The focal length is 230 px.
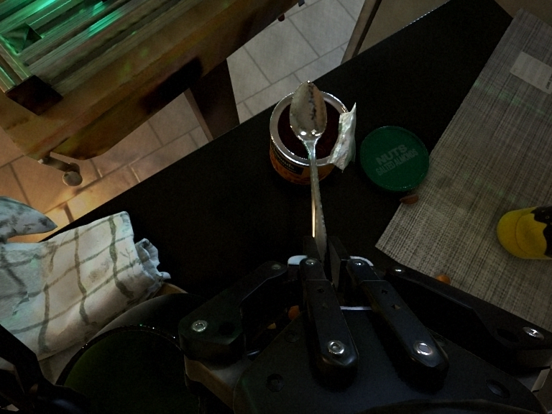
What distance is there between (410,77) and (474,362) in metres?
0.364

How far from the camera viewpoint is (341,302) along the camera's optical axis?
259 millimetres

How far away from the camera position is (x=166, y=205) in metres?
0.275

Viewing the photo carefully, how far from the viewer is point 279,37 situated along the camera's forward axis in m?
1.225

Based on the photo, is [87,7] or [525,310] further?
[87,7]

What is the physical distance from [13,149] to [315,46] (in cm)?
153.2

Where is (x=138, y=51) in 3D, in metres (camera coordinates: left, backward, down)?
(0.198, -0.333, -0.224)

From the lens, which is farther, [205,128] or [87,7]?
[205,128]

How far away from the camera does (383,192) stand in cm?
28.7

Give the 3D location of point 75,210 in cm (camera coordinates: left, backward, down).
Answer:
(87.0, -100.4, 1.7)

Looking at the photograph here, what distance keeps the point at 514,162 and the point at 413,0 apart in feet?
1.697

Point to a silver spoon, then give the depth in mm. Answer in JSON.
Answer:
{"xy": [312, 99], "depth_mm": 210}

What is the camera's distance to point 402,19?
608 millimetres

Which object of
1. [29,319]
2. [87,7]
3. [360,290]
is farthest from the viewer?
[87,7]

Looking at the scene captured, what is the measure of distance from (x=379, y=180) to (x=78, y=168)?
50.8cm

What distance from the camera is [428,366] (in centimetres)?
6.2

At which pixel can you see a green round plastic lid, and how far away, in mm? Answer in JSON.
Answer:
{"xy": [386, 162], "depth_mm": 288}

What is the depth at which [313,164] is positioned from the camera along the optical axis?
0.183 meters

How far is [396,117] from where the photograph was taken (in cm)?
31.0
